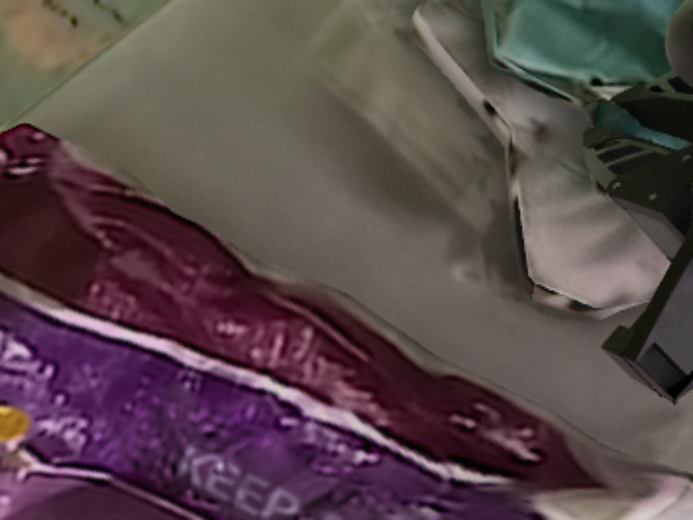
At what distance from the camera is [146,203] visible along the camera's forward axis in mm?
453

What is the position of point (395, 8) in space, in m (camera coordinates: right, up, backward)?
(0.020, 0.105, -0.550)

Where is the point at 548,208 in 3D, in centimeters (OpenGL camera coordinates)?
(7.4, 1.9, -49.5)

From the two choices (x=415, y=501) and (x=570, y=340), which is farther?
(x=570, y=340)

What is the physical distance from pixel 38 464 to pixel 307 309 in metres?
0.112

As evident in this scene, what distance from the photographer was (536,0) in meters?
0.503

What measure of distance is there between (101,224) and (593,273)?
0.179m

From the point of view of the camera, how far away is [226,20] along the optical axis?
561mm

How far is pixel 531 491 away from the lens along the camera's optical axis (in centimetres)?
43.0

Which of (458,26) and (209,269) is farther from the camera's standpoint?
(458,26)

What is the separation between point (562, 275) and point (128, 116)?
0.198m

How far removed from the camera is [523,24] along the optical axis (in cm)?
50.1

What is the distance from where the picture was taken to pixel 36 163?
0.480m

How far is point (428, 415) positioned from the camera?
45.4 cm

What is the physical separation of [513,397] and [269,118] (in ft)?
0.553

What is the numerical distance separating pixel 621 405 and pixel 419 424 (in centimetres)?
8.9

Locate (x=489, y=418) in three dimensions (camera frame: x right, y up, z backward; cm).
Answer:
(4.8, -5.3, -44.9)

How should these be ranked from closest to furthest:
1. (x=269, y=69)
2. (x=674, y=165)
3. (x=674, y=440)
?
(x=674, y=165) → (x=674, y=440) → (x=269, y=69)

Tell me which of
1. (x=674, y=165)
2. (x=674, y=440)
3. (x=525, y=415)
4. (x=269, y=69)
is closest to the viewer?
(x=674, y=165)

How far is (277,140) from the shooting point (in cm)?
54.5

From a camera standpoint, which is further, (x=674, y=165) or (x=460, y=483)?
(x=460, y=483)

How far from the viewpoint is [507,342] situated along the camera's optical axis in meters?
0.513

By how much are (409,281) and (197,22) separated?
0.148m
